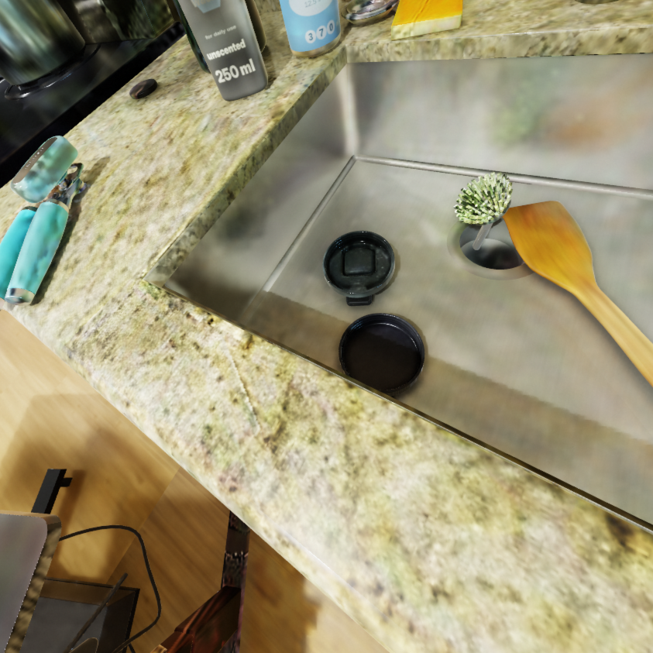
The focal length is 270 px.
Identify the one closer to the camera: the wooden spatula at (536, 232) or the teal can opener at (14, 256).
teal can opener
What's the length of the vector from the wooden spatula at (536, 232) to the spot at pixel (462, 256) in cm? Digits only.
8.5
Can you tell how far the black lid at (386, 351) is from the camera in cm? Digits only.
32.3
how far between the steel pot at (3, 29) and the spot at pixel (496, 307)
I need it in cm. Digits only.
94.2
Farther one, the spot at pixel (288, 424) or the spot at pixel (107, 556)?
spot at pixel (107, 556)
From the camera's point of view, which is nearer: the spot at pixel (220, 399) or the steel pot at (3, 29)?
spot at pixel (220, 399)
Which is more close to camera, the spot at pixel (94, 233) or the spot at pixel (496, 307)?
spot at pixel (94, 233)
